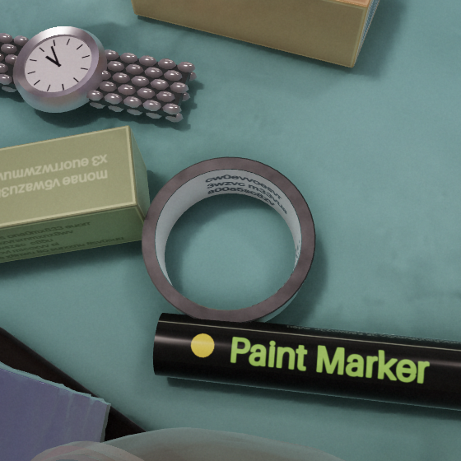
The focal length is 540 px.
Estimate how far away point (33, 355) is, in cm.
12.4
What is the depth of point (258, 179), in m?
0.125
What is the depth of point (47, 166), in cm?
12.5
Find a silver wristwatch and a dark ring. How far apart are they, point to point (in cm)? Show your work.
Silver wristwatch: at (66, 74), depth ≈ 14.9 cm
Dark ring: at (197, 188), depth ≈ 13.2 cm
Offset across the image ≈ 4.9 cm
Depth offset = 14.9 − 13.2 = 1.7 cm
Distance = √(offset across the image² + depth offset²) = √(4.9² + 1.7²) = 5.2 cm
